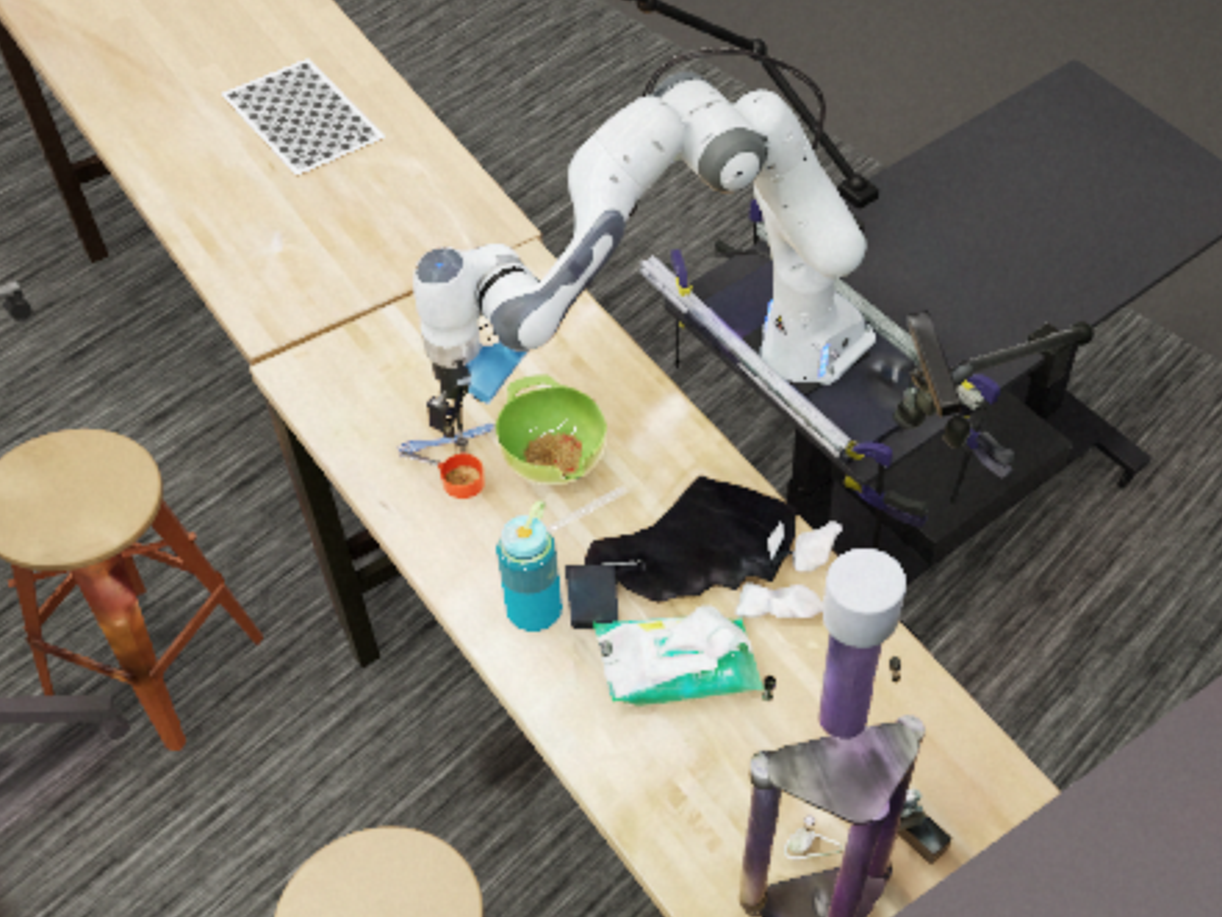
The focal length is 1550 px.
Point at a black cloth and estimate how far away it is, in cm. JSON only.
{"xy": [749, 524], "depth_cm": 263.1}
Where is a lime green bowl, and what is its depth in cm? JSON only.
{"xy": [514, 436], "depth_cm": 269.2}
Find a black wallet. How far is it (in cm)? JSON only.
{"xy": [591, 588], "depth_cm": 253.0}
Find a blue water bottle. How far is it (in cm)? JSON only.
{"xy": [522, 585], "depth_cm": 239.1}
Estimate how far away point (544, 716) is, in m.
2.419
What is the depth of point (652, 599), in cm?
253.3
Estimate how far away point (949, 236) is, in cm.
318.5
